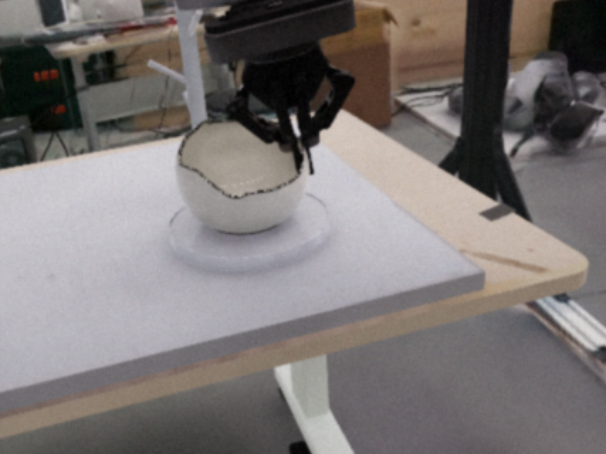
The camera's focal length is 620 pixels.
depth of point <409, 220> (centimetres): 67.0
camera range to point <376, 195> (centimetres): 73.1
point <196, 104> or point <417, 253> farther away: point <196, 104>
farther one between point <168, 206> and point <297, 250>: point <168, 206>
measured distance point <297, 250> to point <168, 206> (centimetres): 21.3
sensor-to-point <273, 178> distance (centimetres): 69.3
